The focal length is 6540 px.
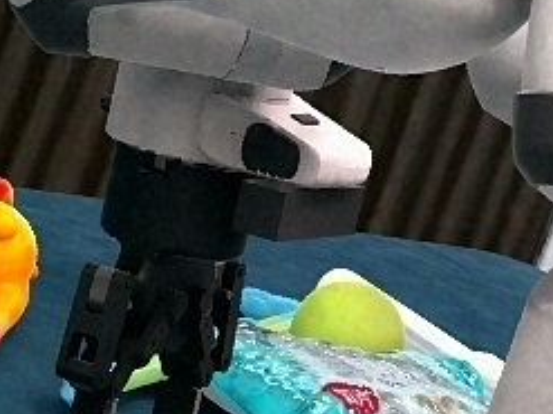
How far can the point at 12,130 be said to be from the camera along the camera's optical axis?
4.242m

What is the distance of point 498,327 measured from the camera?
163.24 inches

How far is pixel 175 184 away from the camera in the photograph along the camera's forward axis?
127.81 inches

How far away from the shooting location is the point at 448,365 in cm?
374.6

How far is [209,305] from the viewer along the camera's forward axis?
129.94 inches

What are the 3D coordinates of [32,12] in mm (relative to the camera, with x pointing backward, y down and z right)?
(-3136, -93, -117)

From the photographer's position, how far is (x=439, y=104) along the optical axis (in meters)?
4.364

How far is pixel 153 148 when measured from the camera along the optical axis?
3.241 meters

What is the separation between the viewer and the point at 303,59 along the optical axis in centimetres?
315.3

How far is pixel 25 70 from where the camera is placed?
4233 mm
